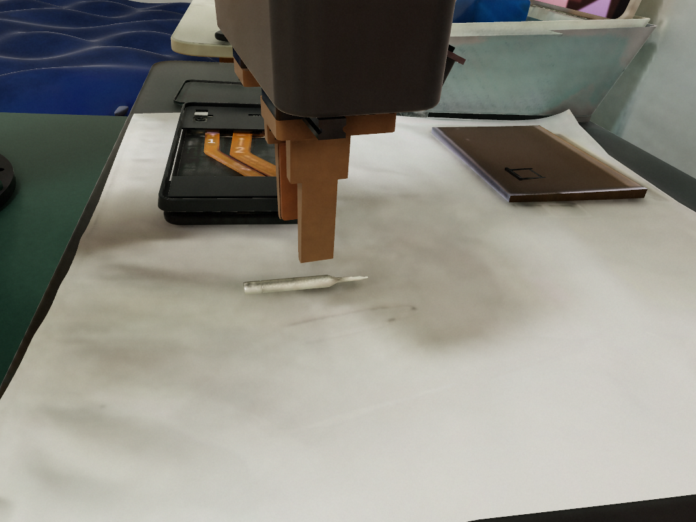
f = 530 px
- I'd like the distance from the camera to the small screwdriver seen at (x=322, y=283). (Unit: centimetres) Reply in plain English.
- Estimated at 23.9 centimeters.
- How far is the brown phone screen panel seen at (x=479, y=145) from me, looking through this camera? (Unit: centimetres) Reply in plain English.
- 41.9 centimeters or so.
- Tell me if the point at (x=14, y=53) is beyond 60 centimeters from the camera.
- yes
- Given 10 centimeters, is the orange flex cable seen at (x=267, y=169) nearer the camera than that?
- no
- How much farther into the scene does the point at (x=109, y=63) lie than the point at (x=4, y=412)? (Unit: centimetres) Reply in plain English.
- Depth difference is 94.9 centimeters.
